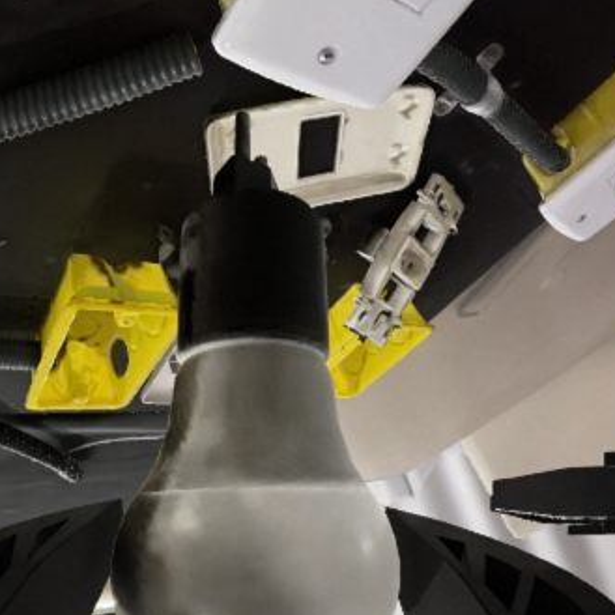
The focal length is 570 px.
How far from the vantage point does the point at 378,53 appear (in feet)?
0.642

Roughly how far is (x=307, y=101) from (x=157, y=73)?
78mm

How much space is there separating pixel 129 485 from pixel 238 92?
0.562 metres

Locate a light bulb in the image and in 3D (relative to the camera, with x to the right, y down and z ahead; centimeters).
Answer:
(271, 556), at (-0.5, 3.8, 8.3)

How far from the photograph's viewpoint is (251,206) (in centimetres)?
12.0

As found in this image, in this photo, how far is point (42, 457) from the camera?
44.6 centimetres

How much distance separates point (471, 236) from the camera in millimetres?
422

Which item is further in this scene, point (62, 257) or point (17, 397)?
point (17, 397)

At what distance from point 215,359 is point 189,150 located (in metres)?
0.186

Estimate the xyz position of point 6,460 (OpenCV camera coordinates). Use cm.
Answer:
(-30.1, 14.7, 49.9)

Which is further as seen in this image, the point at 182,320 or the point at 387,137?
the point at 387,137

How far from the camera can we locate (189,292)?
0.388 feet

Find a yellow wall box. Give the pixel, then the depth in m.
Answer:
(85, 292), 0.276 m

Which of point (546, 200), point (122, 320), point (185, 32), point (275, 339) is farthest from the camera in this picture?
point (546, 200)

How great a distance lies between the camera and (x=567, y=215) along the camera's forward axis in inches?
13.37

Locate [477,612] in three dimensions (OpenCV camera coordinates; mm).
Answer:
(25, 42, 70)

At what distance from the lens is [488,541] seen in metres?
0.094

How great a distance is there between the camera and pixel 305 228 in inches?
4.88

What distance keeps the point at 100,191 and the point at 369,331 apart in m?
0.183
